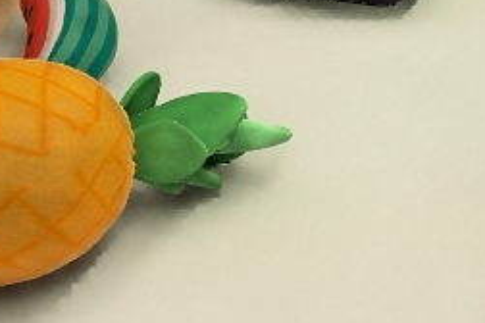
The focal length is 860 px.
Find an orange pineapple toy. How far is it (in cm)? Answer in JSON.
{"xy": [52, 179], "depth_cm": 29.4}
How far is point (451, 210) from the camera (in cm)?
37.9
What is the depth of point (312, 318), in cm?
31.7
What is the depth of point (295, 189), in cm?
39.3
